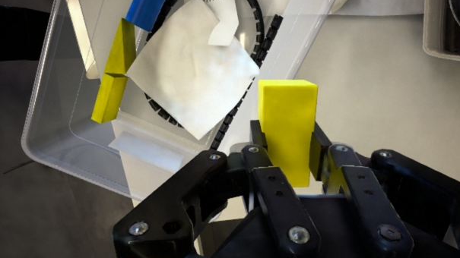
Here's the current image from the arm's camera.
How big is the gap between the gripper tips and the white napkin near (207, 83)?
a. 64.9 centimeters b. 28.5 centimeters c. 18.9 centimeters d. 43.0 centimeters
c. 18.9 centimeters

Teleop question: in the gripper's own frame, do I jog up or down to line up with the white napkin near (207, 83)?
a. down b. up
a. down

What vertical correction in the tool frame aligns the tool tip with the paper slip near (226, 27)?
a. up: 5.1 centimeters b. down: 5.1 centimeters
a. up: 5.1 centimeters

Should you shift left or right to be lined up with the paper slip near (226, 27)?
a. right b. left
b. left

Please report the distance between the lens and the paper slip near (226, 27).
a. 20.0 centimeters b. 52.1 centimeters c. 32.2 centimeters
c. 32.2 centimeters

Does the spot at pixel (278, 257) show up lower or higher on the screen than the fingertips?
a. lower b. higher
a. lower

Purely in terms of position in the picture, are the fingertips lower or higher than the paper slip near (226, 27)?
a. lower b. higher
a. lower

